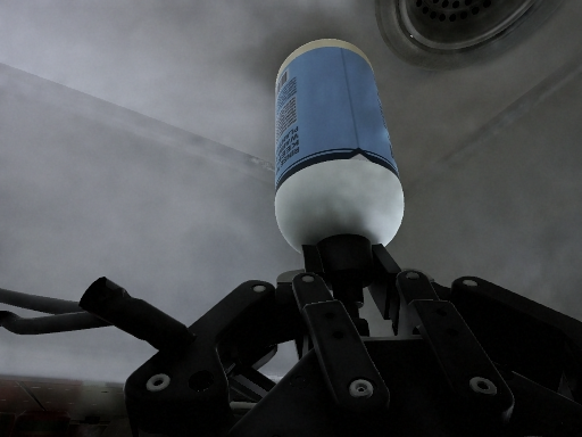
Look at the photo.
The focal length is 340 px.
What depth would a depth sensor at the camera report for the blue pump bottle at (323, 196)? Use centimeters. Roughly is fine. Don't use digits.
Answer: fifteen centimetres
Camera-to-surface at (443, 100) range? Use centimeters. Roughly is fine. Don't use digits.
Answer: twenty-seven centimetres
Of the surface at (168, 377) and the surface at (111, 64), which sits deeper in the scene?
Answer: the surface at (111, 64)
